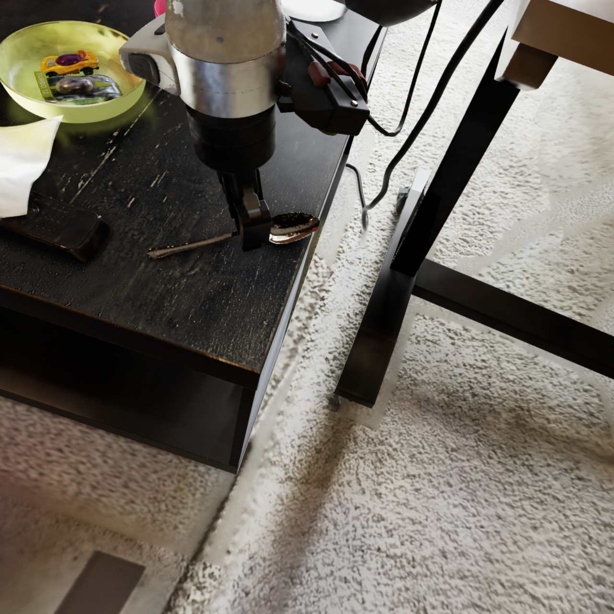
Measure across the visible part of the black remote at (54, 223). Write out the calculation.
Physical size: about 5.8 cm
Edge pixels: (45, 250), (63, 201)
Apparent size = sqrt((63 - 45)^2 + (250 - 201)^2) = 52 px
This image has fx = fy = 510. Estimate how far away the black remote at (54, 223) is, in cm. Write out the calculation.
Depth = focal length * physical size / apparent size = 510 * 5.8 / 52 = 56.9 cm
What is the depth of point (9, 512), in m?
0.739
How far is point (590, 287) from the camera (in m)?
1.208
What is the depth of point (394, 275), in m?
0.946
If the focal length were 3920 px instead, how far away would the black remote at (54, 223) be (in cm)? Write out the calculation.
Depth = focal length * physical size / apparent size = 3920 * 5.8 / 52 = 437.2 cm
